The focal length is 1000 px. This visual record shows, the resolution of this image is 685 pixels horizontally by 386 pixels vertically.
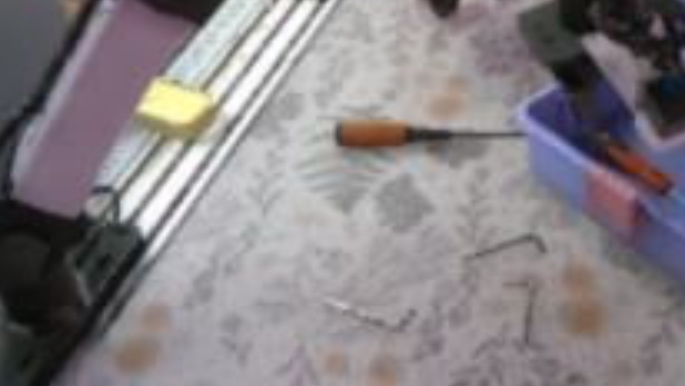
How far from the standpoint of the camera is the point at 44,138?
69.0 centimetres

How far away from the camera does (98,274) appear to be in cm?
85.4

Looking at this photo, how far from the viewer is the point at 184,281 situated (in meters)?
0.871

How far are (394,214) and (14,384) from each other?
34.4 cm

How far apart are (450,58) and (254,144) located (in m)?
0.233

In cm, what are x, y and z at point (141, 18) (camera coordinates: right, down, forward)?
(-12.6, -10.9, 62.1)

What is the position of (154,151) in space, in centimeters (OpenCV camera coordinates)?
(-19.0, -4.3, 101.2)

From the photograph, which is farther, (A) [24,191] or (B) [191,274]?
(B) [191,274]

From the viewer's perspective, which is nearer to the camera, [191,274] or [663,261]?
[663,261]

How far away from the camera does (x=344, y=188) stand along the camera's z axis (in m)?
0.932

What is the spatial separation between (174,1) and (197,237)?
0.345 meters

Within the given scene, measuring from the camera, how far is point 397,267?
0.853 m

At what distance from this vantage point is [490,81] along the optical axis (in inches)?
40.26

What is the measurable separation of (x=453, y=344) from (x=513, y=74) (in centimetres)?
34.8

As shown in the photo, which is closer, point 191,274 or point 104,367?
point 104,367

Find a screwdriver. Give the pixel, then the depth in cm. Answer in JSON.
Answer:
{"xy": [380, 131], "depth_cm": 95.0}

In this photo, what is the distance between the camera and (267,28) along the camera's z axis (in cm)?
113.9

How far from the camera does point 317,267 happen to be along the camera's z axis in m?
0.864
